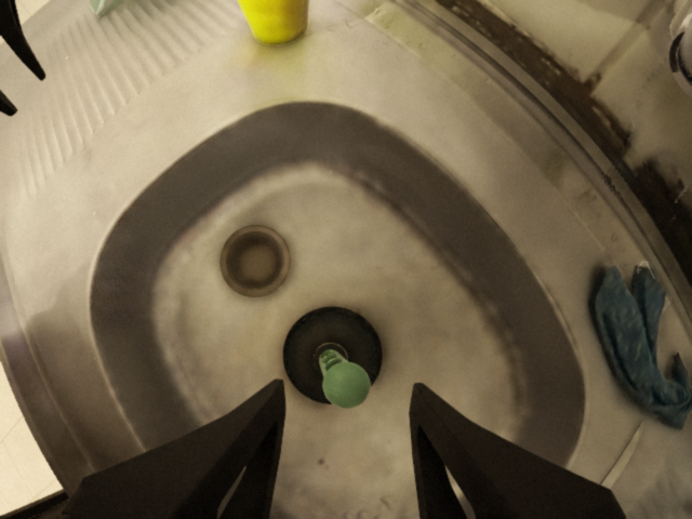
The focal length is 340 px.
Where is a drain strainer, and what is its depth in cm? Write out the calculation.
Pixel: (248, 273)
Edges: (255, 224), (255, 297)
Size in the image = 297 - 224 = 73 px
Real size ≈ 6.9 cm
Distance = focal length * real size / size in the image = 340 * 6.9 / 73 = 32.1 cm
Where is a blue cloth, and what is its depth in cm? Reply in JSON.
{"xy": [637, 373], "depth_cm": 19.3}
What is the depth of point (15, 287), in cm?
21.8
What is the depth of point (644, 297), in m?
0.207
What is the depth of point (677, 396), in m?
0.185
